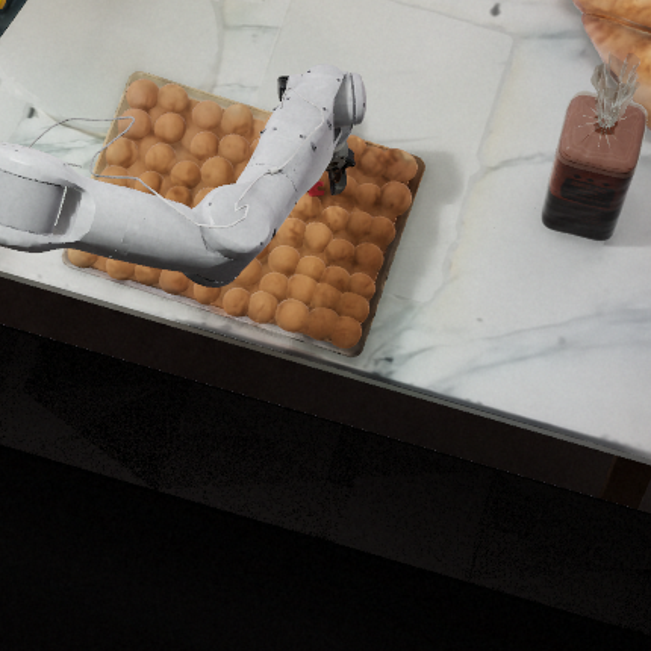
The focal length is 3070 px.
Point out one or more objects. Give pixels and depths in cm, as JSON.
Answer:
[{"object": "baking tray", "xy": [247, 320], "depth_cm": 437.2}, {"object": "loaf", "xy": [577, 188], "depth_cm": 430.7}]

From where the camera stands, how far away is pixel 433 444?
506.4 centimetres

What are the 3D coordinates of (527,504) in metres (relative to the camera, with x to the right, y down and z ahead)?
(0.164, 0.146, 2.494)

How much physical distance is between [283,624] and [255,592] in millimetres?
69

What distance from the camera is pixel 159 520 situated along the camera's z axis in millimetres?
2472

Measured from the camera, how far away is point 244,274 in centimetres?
438.1

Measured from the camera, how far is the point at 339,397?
508.8cm

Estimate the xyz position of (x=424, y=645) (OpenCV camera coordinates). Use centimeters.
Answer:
(8.3, 26.7, 256.7)

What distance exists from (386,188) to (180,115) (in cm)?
32.2

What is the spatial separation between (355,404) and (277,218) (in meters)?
1.122

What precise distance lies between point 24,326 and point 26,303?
4.1cm

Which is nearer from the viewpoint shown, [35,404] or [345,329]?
[35,404]

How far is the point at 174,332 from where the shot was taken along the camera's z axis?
16.796 feet

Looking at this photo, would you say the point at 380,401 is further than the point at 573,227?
Yes

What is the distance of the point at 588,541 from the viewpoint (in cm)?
252.9

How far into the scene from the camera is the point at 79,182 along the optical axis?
3843 mm

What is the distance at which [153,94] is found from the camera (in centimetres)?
448.4

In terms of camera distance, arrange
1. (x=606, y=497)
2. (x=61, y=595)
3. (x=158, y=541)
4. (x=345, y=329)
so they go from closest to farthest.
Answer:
(x=158, y=541) → (x=61, y=595) → (x=345, y=329) → (x=606, y=497)
